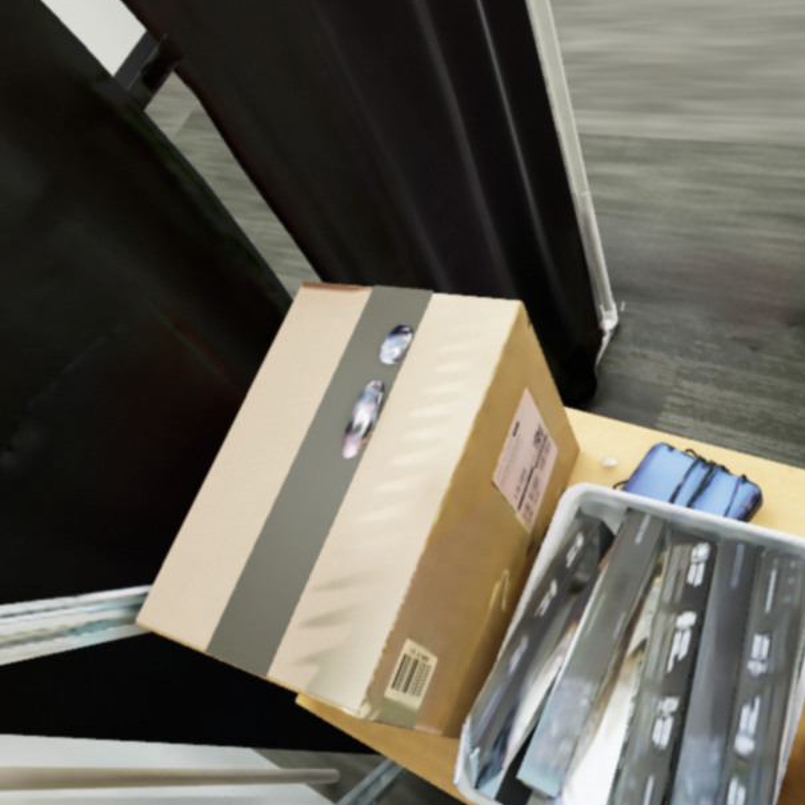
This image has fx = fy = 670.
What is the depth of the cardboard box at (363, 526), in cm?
60.1
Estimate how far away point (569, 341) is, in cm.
195.4
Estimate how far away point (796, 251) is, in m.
1.965
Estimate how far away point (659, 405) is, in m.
1.925
